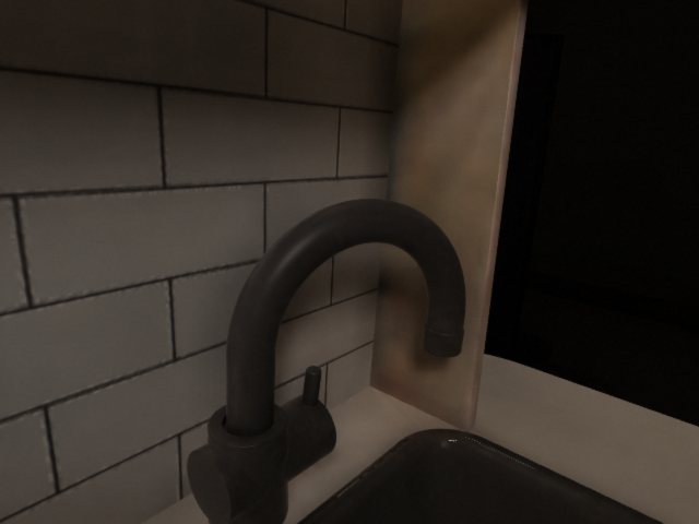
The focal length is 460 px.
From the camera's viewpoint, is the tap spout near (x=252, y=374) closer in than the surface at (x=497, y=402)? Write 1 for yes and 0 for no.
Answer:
1
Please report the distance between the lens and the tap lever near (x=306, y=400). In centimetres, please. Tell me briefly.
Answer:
Depth: 22.4 cm.
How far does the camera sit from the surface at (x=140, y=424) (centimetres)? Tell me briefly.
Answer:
Approximately 19.4 cm.
